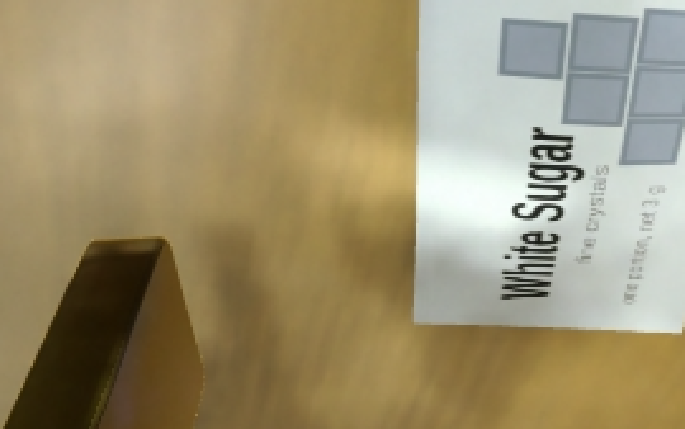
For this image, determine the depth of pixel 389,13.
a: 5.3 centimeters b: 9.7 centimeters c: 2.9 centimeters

b

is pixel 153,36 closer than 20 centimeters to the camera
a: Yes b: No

a

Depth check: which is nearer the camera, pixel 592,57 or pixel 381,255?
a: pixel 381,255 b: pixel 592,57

b

